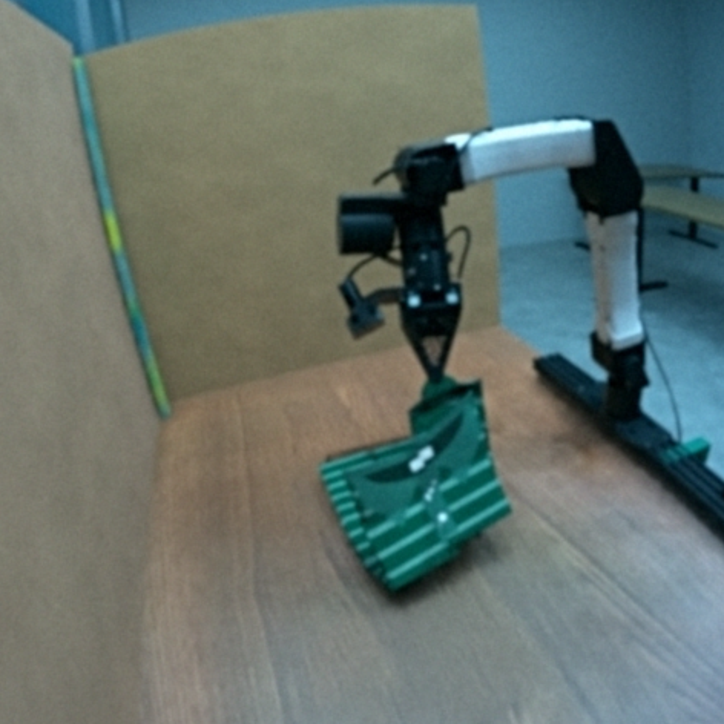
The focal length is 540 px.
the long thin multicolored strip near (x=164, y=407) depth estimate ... 104.7 cm
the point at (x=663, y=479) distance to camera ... 70.0 cm
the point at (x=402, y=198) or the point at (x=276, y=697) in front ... The point at (x=276, y=697)
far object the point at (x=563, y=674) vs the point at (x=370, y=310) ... The point at (x=370, y=310)
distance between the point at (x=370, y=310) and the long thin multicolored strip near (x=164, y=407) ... 62.9 cm
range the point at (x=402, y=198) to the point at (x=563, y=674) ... 53.9 cm
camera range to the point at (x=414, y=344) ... 59.1 cm
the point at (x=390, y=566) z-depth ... 55.3 cm
